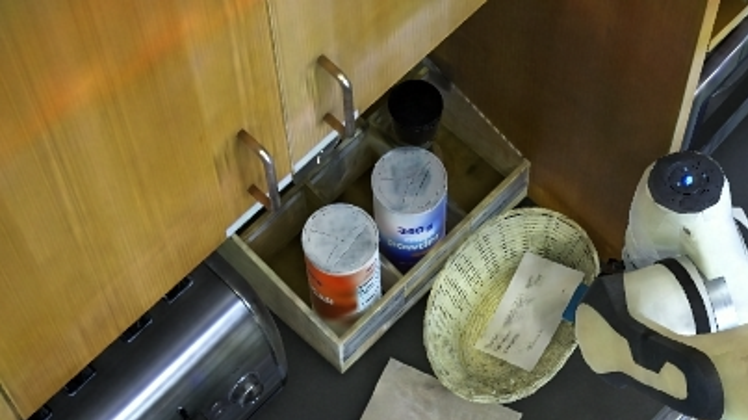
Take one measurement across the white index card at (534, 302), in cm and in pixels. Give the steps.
True size ≈ 12.7 cm
Opposite edges: (503, 360), (556, 262)
Size in pixels = sqrt((556 - 503)^2 + (360 - 262)^2) = 111 px
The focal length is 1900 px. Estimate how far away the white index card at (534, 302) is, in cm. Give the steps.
Distance from the camera = focal length * true size / size in pixels = 1900 * 12.7 / 111 = 217.4 cm
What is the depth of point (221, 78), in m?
1.378
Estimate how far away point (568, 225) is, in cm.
208.1
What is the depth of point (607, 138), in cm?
187.8
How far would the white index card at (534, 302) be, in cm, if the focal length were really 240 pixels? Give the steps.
Distance from the camera = focal length * true size / size in pixels = 240 * 12.7 / 111 = 27.5 cm
